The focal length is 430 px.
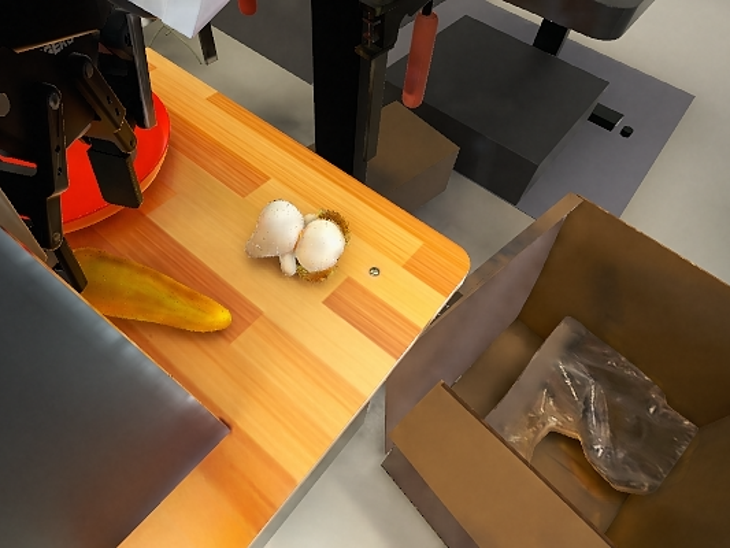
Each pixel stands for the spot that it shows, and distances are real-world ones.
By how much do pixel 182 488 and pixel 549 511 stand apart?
386 millimetres

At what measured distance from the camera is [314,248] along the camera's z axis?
0.280 metres

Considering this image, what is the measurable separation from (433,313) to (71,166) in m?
0.299

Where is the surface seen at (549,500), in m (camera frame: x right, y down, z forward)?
(0.190, 0.233, 0.441)

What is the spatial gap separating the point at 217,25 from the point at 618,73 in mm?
1408

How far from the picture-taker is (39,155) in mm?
168

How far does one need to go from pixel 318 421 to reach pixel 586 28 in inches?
12.06

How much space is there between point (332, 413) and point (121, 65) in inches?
8.92

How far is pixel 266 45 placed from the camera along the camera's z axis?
4.677ft

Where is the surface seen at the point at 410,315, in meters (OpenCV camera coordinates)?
(0.031, 0.028, 0.291)

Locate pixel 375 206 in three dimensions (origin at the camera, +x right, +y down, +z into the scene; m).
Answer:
(0.009, -0.054, 0.342)

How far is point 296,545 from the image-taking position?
695 millimetres

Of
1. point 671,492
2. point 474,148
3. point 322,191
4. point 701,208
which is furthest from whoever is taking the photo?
point 701,208

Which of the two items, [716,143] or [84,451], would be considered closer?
[84,451]

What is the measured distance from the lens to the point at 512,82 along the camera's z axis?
1174 mm

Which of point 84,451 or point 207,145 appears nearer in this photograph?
point 84,451

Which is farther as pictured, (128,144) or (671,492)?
(671,492)

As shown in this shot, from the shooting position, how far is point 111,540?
199 mm

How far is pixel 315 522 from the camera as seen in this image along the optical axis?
715mm

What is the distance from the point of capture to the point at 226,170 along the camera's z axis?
0.351m

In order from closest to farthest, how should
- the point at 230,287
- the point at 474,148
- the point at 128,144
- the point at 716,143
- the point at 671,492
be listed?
the point at 128,144, the point at 230,287, the point at 671,492, the point at 474,148, the point at 716,143

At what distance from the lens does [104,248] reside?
30.2 cm

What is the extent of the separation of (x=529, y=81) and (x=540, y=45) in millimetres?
213
